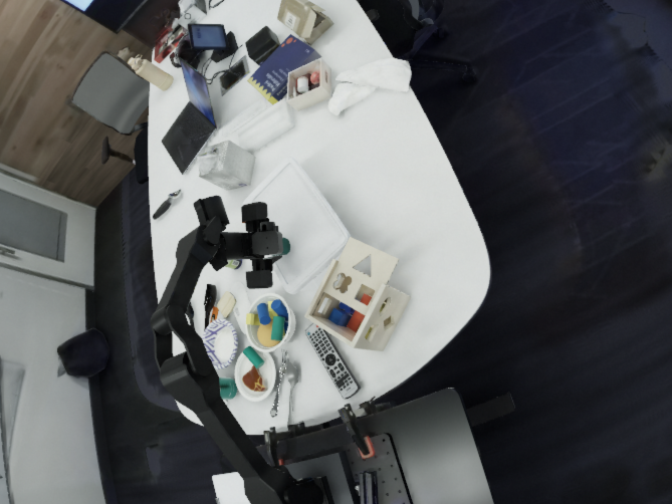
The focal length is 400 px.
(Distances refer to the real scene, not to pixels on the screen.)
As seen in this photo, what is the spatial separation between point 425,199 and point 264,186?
0.423 m

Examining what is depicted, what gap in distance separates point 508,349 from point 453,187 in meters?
0.825

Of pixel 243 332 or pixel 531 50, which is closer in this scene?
pixel 243 332

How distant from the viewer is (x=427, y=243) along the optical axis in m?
0.898

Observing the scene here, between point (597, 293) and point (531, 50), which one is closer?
point (597, 293)

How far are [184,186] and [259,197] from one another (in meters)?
0.586

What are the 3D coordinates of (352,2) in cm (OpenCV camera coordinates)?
(6.4, -91.6, 127.7)

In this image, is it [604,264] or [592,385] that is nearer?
[592,385]

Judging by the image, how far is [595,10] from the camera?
1.496 metres

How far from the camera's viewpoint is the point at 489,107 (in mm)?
1703

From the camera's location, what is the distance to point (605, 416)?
113.8 centimetres

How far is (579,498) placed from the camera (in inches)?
42.80

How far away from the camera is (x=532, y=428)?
1.269 m

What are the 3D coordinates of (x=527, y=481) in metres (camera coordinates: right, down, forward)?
(0.724, 0.854, 1.212)

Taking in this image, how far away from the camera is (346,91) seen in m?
1.119

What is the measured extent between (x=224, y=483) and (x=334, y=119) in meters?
1.035

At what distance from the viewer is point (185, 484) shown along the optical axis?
2.065 m

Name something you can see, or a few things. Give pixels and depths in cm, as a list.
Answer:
- chair (143, 166): 239.2 cm
- touch panel (217, 34): 155.6 cm
- remote control (339, 371): 90.1 cm
- wooden shape sorter box (355, 285): 81.6 cm
- cardboard box (309, 16): 122.0 cm
